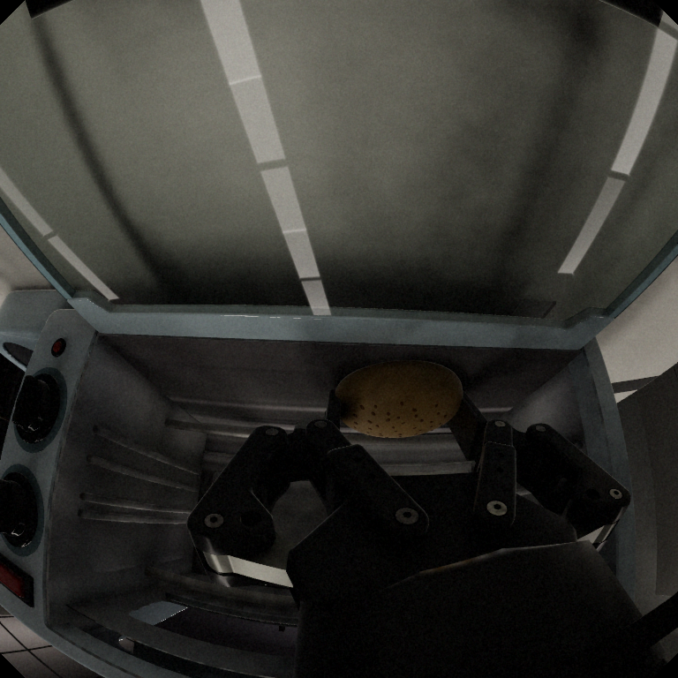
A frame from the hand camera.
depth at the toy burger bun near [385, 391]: 0.135 metres
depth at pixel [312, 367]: 0.149 metres
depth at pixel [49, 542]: 0.077 metres
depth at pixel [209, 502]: 0.076 metres
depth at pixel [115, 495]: 0.132 metres
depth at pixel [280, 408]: 0.205 metres
